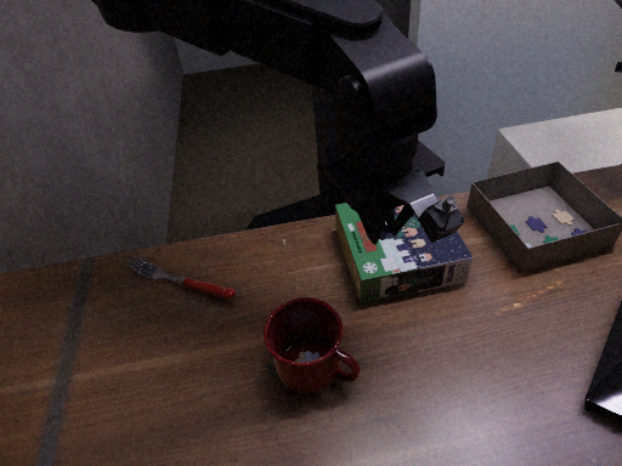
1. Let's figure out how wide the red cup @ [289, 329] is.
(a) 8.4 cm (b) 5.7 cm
(a)
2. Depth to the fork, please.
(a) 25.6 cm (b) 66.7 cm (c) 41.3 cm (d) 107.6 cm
(b)
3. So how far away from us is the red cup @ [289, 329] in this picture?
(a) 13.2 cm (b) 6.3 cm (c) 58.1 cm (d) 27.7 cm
(c)
